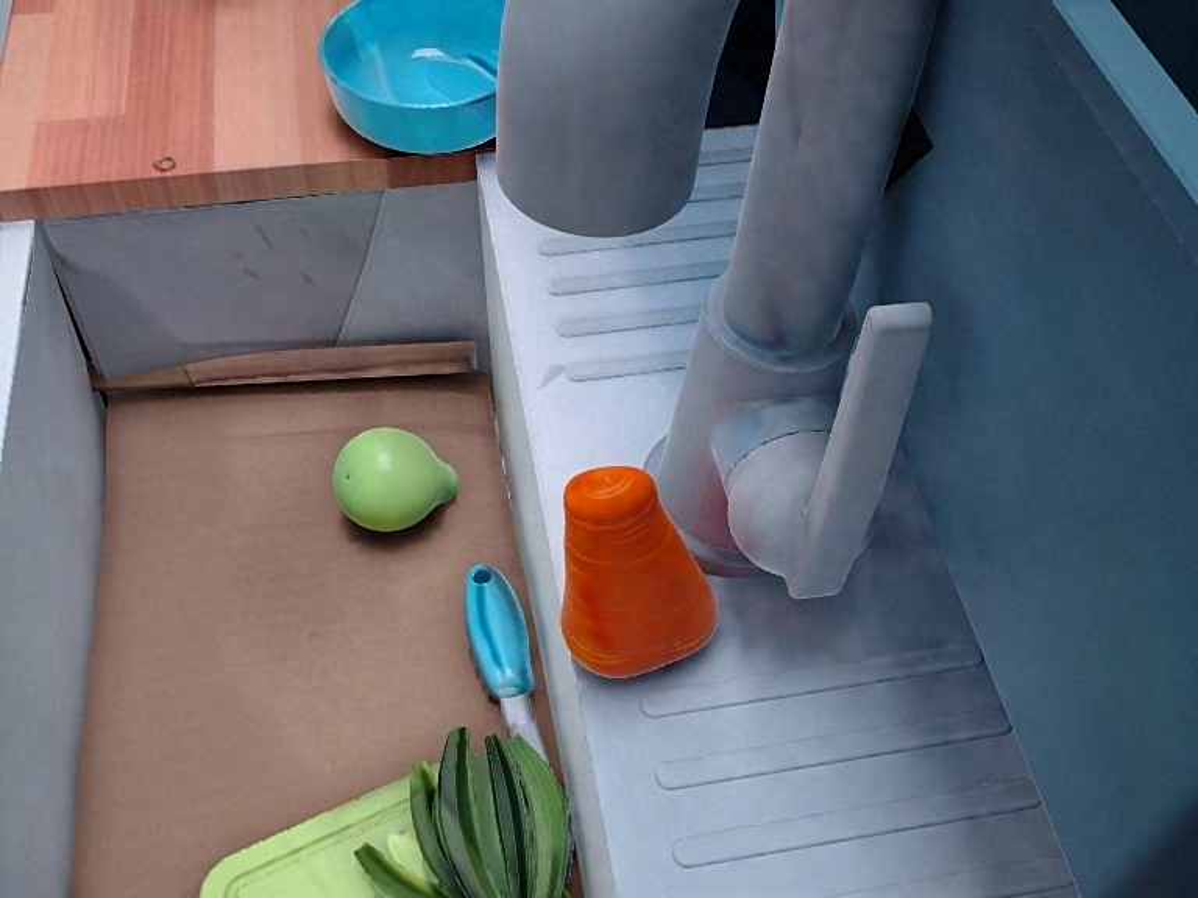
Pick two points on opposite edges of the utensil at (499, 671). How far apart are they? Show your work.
Actual span: about 1.6 cm
Edges: (480, 675), (530, 665)
Span in the image = sqrt((530 - 480)^2 + (675 - 665)^2) = 51 px
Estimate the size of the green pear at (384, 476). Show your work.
Actual span: about 3.7 cm
Edges: (349, 441), (424, 515)
Span in the image = sqrt((424 - 349)^2 + (515 - 441)^2) = 105 px
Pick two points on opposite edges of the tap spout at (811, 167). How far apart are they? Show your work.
Actual span: about 2.6 cm
Edges: (753, 155), (885, 183)
Span in the image = sqrt((885 - 753)^2 + (183 - 155)^2) = 135 px
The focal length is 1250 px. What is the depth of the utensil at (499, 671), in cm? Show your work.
Depth = focal length * actual span / span in the image = 1250 * 1.6 / 51 = 39.2 cm
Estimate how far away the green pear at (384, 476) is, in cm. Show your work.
Depth = focal length * actual span / span in the image = 1250 * 3.7 / 105 = 44.0 cm
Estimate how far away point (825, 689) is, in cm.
29.9
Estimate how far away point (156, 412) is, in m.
0.48
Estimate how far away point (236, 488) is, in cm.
46.8
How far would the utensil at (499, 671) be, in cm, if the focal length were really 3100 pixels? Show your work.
Depth = focal length * actual span / span in the image = 3100 * 1.6 / 51 = 97.3 cm
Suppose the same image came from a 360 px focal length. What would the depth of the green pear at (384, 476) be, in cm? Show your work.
Depth = focal length * actual span / span in the image = 360 * 3.7 / 105 = 12.7 cm
